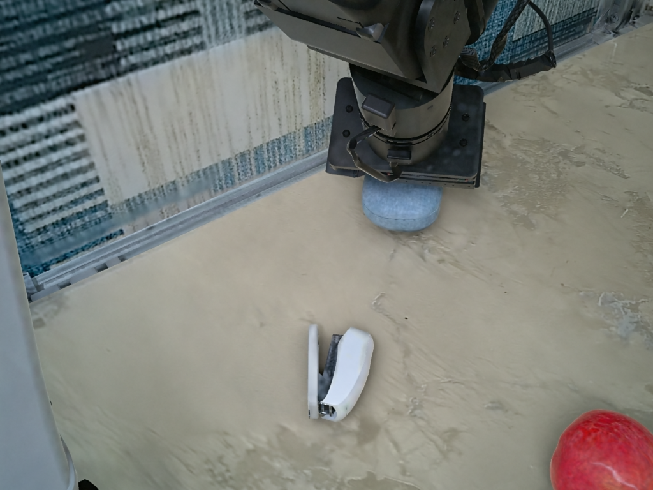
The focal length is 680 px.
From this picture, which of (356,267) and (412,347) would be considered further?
(356,267)

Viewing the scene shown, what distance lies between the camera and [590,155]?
22.91 inches

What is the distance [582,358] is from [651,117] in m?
0.29

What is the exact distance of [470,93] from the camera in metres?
0.46

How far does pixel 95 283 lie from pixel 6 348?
0.33 meters

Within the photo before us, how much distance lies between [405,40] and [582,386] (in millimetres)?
254

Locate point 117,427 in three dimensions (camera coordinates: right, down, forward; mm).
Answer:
(-129, 112, 418)

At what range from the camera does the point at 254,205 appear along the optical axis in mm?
553

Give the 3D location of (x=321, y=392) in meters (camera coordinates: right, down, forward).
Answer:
(-0.003, 0.089, 0.408)

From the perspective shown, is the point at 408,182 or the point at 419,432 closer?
the point at 419,432

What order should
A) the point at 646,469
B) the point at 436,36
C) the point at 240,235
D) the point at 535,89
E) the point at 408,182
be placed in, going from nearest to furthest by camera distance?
the point at 436,36 → the point at 646,469 → the point at 408,182 → the point at 240,235 → the point at 535,89

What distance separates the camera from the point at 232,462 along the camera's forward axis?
399mm

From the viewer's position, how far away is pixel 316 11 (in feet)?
0.91

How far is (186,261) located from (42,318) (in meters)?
0.11

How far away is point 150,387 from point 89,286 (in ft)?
0.35

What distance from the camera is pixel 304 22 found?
0.29 metres

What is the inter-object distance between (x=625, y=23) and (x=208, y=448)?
26.53 inches

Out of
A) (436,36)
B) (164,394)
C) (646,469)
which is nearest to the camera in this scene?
(436,36)

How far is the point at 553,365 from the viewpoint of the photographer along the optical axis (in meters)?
0.44

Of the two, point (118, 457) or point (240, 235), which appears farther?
point (240, 235)

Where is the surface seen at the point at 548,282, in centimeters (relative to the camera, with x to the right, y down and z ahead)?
(15.9, 2.7, 48.6)

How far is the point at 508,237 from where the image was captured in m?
0.52

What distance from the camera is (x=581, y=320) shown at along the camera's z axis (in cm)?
46.1
